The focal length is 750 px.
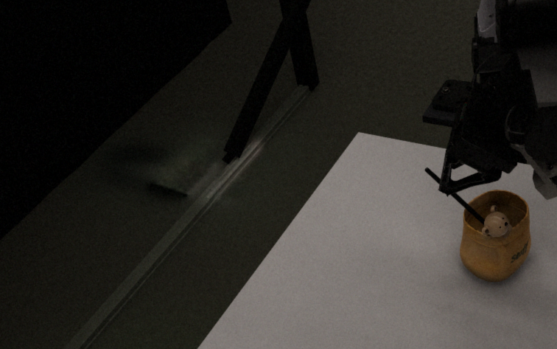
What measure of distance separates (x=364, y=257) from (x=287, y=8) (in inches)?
58.36

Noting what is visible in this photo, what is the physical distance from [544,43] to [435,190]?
0.380 metres

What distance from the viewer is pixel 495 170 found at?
779 mm

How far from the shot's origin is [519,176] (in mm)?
1020

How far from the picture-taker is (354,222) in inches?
39.97

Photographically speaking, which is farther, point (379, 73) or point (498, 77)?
point (379, 73)

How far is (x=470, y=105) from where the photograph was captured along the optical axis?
2.571ft

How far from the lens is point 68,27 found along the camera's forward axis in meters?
2.406

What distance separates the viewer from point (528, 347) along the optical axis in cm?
81.5

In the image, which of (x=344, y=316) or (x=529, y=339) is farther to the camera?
(x=344, y=316)

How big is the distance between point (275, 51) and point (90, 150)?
0.754 metres

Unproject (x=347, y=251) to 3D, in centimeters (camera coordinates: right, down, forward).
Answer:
(9.0, 10.0, 97.7)

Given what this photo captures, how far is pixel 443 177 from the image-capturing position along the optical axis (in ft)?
2.712

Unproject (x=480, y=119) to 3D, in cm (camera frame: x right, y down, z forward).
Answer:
(20.4, -5.5, 75.9)

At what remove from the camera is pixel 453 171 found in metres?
1.054

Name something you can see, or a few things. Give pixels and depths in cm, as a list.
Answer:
- tan round pot [503,235]: 83.9 cm

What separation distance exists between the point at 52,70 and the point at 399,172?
1.581 metres

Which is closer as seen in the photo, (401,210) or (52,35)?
(401,210)
